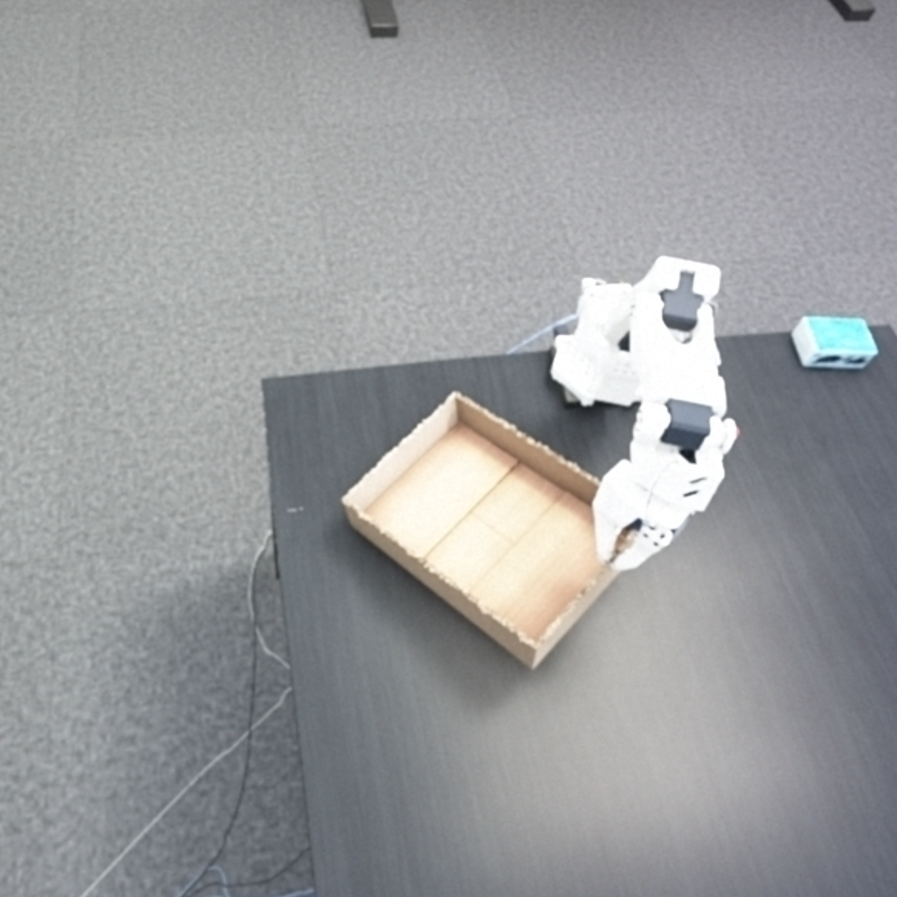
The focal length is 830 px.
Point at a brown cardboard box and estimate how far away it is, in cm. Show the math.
Location: (516, 500)
Edge pixels: (400, 443), (595, 598)
Apparent size = √((595 - 400)² + (598 - 443)²) = 249 px
True size ≈ 23.6 cm
Distance from the camera = focal length · true size / apparent size = 830 · 23.6 / 249 = 78.7 cm
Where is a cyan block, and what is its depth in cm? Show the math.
Location: (829, 334)
Edge pixels: (833, 367), (835, 319)
Apparent size = √((835 - 833)² + (367 - 319)²) = 48 px
True size ≈ 5.6 cm
Distance from the camera = focal length · true size / apparent size = 830 · 5.6 / 48 = 96.8 cm
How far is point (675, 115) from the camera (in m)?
1.961
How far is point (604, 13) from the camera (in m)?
2.189
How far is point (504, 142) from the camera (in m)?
1.871
